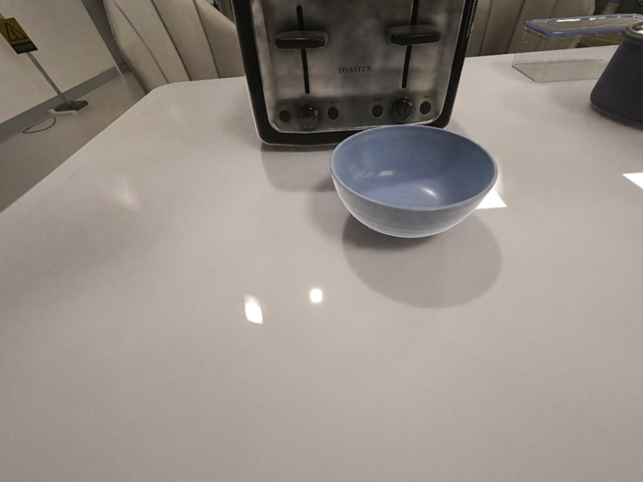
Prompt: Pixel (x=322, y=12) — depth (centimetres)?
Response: That's 24.9 centimeters.

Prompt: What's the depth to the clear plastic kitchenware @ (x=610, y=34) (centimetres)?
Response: Somewhere near 38.1 centimeters.

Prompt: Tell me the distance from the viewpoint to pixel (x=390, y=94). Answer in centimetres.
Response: 30.1 centimeters.

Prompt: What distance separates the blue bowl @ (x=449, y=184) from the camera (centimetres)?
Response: It's 24.6 centimeters away.

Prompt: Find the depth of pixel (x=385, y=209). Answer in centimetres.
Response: It's about 17.3 centimeters away.

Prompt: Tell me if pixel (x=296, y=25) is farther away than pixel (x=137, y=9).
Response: no

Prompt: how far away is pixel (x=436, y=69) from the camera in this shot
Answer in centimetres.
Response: Around 28.5 centimeters.

